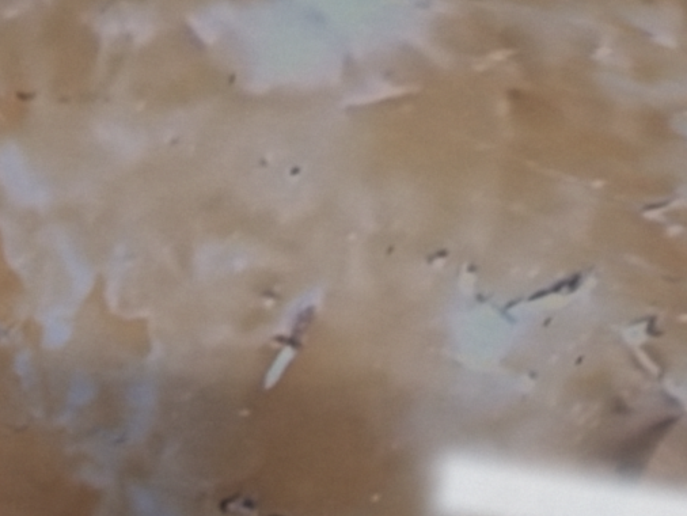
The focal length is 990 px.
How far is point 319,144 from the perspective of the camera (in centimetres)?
26.4

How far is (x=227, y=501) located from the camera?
0.806 feet

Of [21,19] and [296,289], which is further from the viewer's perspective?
[21,19]

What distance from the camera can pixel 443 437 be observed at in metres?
0.24

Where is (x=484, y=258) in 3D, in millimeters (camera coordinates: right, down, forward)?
(36, 0, 253)

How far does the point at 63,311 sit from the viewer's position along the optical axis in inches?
10.23

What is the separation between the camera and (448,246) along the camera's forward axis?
0.26 metres

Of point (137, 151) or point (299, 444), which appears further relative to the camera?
point (137, 151)

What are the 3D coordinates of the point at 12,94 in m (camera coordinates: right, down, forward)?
(-0.091, -0.045, 0.274)

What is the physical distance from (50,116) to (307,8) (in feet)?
0.25

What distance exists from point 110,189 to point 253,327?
54 mm

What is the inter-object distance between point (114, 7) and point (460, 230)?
11.5 centimetres

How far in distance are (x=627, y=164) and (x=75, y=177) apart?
0.480ft

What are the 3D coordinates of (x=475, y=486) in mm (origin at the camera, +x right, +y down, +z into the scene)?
(32, 56, 241)

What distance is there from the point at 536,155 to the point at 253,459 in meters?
0.11

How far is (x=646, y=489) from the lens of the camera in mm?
237

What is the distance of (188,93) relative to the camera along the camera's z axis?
0.27m

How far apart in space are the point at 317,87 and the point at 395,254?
51mm

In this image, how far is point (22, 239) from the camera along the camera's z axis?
0.27m

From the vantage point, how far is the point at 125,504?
248 mm
